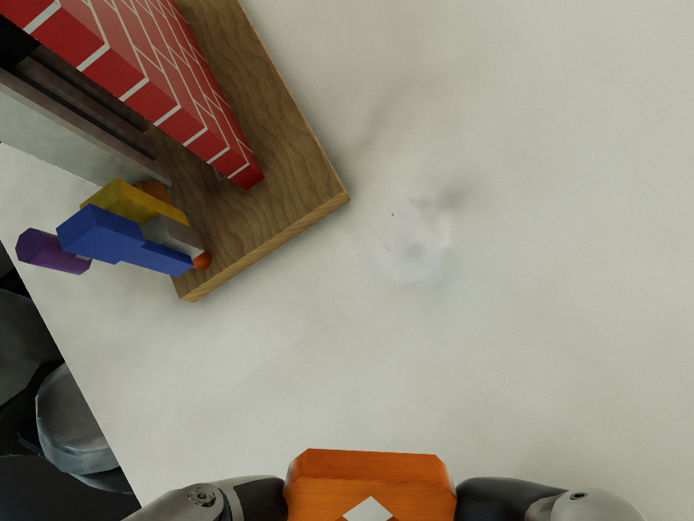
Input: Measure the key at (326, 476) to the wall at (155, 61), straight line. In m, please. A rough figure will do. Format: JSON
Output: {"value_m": 0.19}
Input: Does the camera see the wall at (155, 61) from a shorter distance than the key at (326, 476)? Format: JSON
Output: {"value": false}
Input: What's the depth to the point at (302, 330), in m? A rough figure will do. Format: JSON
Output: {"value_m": 0.24}
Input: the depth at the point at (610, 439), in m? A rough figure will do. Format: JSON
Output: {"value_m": 0.17}
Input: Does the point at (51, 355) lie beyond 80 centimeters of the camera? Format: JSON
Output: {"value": false}
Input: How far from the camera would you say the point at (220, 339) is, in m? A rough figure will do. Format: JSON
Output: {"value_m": 0.25}
